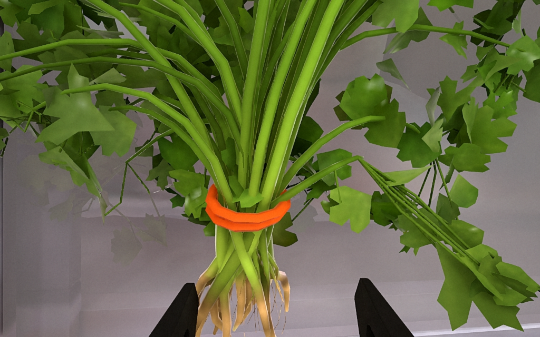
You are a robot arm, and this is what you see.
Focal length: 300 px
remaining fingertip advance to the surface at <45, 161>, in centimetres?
2.7 centimetres
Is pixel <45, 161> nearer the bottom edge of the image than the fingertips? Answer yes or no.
No
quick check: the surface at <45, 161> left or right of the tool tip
Left
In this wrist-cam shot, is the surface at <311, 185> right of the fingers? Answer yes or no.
Yes
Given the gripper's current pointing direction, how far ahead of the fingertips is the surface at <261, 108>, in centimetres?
3.2 centimetres
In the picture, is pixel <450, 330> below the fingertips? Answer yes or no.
Yes
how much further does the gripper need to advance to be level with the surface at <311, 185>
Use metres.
0.042 metres
